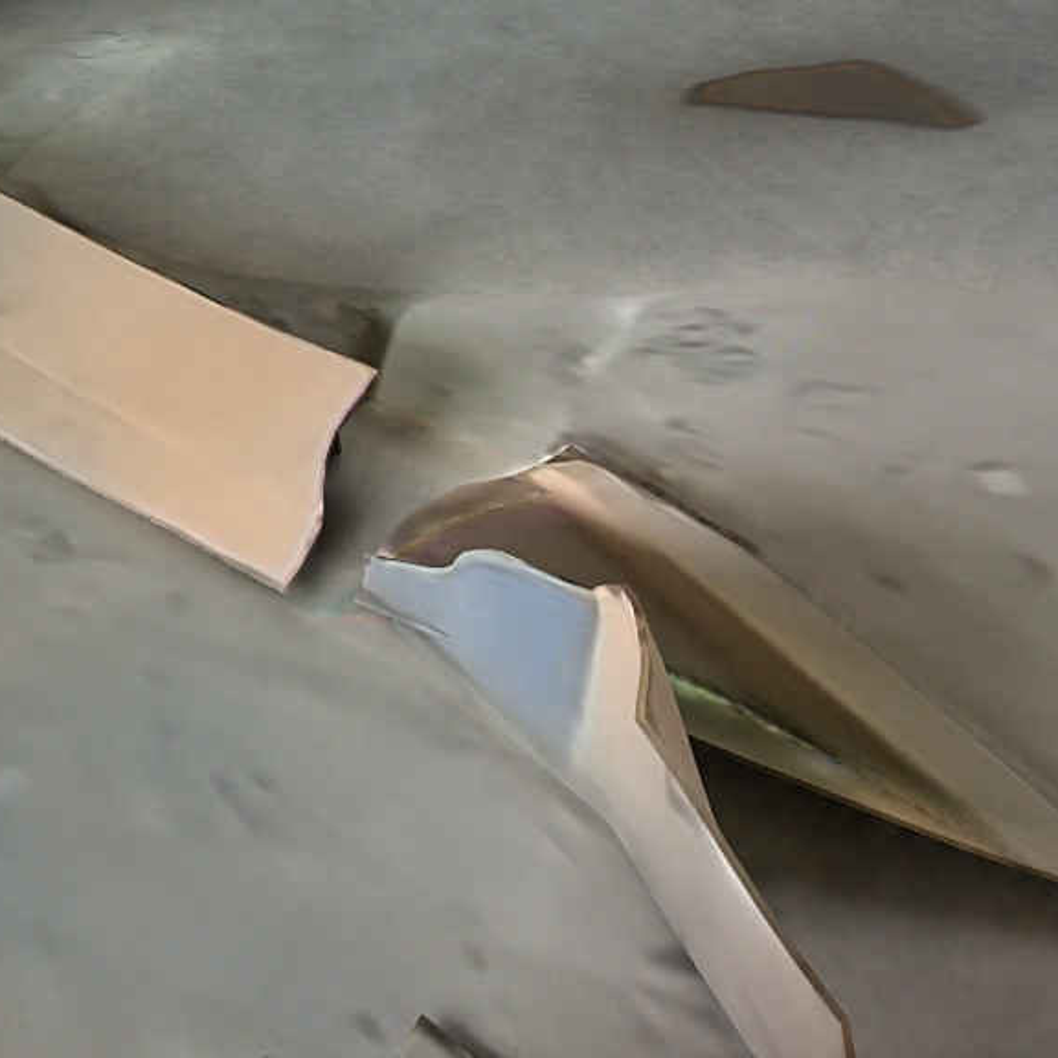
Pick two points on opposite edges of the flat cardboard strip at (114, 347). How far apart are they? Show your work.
Physical span ≈ 12.4 cm
Endpoints: (56, 469), (153, 268)
Apparent span = sqrt((153 - 56)^2 + (469 - 268)^2) = 223 px
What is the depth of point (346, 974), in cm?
41.0
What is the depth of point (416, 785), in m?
0.463
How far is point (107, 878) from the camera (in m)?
0.429
